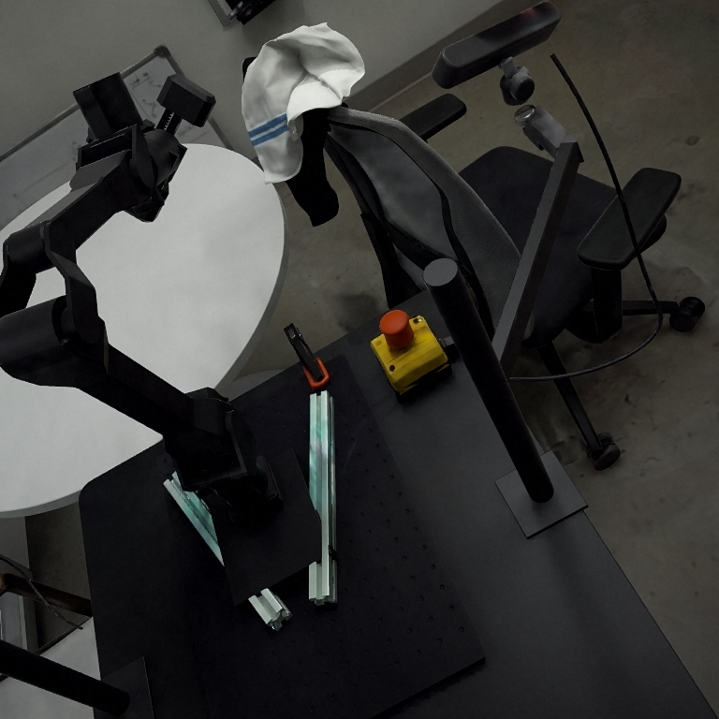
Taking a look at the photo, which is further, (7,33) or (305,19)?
(305,19)

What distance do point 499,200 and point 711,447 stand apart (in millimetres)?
690

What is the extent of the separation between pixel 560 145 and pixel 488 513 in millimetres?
406

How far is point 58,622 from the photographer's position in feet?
6.86

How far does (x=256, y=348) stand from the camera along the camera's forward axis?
7.801ft

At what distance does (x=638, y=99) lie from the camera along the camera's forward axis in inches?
92.20

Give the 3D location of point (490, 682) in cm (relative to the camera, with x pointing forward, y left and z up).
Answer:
(79.4, -13.0, -32.1)

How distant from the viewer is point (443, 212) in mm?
1304

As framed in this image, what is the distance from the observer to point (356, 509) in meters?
0.95

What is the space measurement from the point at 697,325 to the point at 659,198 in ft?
1.90

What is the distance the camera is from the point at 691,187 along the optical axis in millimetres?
2083

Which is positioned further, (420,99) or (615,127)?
(420,99)

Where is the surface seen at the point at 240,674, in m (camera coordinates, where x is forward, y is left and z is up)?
(0.886, 0.132, -0.349)

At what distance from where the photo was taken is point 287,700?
2.783 ft

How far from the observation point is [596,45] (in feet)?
8.37

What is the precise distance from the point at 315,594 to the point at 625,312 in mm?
1210

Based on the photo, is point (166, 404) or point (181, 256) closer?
point (166, 404)
